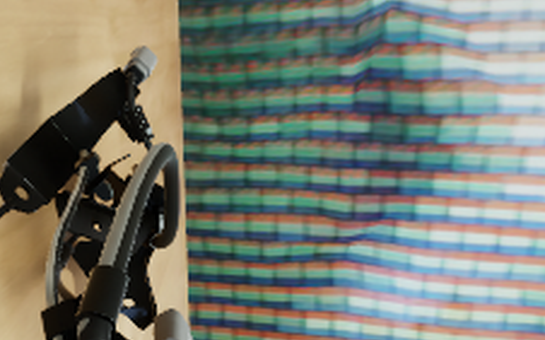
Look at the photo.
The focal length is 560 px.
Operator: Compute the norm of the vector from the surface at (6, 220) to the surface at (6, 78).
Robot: 7.1 centimetres.
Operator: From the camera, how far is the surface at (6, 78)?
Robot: 25.9 centimetres.
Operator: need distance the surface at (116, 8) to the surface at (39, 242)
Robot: 17.8 centimetres.
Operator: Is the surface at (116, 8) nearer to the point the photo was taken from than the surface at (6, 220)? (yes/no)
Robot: No.
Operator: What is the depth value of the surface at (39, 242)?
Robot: 29.7 centimetres.
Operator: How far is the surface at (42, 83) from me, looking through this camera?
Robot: 29.2 centimetres.
